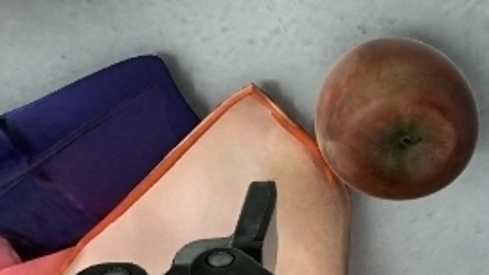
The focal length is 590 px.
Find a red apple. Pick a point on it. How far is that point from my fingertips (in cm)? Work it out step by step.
Where the fingertips would meet: at (427, 193), depth: about 17.1 cm
Red apple: at (394, 112), depth: about 20.8 cm
Ahead = object depth - fingertip depth = 20.8 - 17.1 = 3.7 cm
Right of the fingertips: about -0.5 cm
Down from the fingertips: about -2.4 cm
Total distance = sqrt(ahead^2 + right^2 + down^2) = sqrt(3.7^2 + (-0.5)^2 + (-2.4)^2) = 4.4 cm
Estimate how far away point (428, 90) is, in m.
0.208
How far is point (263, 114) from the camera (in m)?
0.263
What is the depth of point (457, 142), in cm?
21.5
